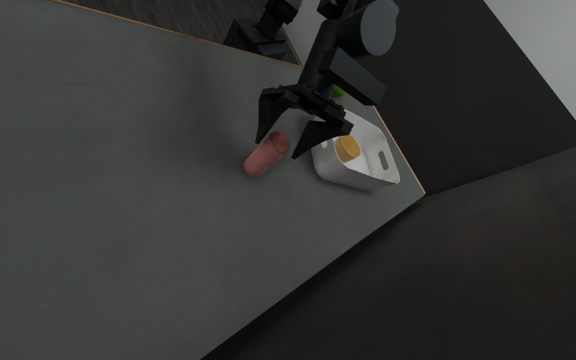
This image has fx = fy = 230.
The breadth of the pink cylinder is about 1.6 in.
